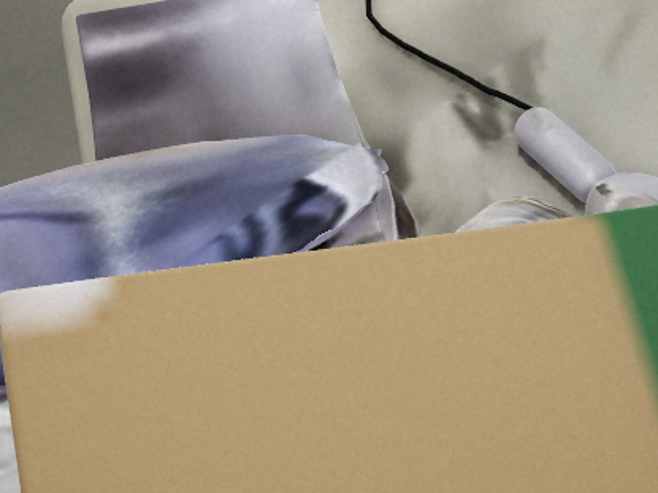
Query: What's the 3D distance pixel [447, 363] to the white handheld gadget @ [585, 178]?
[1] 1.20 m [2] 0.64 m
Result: 2
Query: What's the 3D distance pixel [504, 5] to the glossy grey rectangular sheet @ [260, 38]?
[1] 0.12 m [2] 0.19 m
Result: 2
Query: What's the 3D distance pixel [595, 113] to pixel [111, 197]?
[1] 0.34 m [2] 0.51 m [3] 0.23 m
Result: 1
